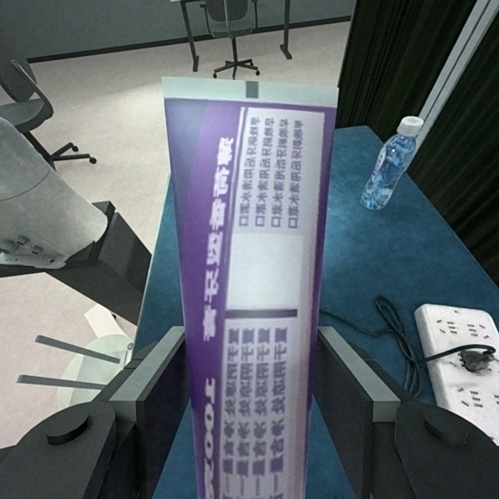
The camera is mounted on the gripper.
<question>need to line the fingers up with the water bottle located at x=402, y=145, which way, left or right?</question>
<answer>Right, as far as I can tell.</answer>
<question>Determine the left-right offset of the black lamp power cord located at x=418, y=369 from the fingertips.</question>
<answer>Estimate: 22.6 cm to the right.</answer>
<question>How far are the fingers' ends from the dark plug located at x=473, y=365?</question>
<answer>approx 35.3 cm</answer>
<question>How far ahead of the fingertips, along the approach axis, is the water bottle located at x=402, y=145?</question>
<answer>Looks like 30.8 cm.</answer>
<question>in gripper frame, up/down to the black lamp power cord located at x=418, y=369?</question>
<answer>13.8 cm down in the tool frame.</answer>
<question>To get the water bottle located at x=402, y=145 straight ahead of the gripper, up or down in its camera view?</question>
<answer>Head up to aim at the water bottle located at x=402, y=145.</answer>
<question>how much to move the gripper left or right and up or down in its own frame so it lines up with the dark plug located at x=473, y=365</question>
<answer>Aligning the claw with the dark plug located at x=473, y=365 in the end effector's frame takes 27.4 cm to the right and 11.8 cm down.</answer>
